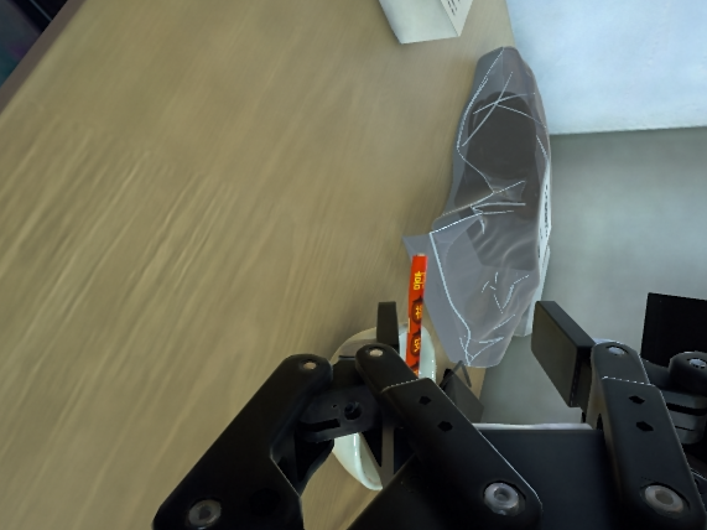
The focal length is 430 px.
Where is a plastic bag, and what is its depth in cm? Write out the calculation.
Location: (505, 270)
Edge pixels: (437, 335), (541, 98)
Apparent span = sqrt((541 - 437)^2 + (335 - 98)^2) = 259 px
Physical span: about 32.2 cm
Depth = focal length * physical span / apparent span = 430 * 32.2 / 259 = 53.5 cm
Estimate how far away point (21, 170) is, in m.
0.171
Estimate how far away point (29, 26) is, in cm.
52.6
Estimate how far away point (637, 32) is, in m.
0.640
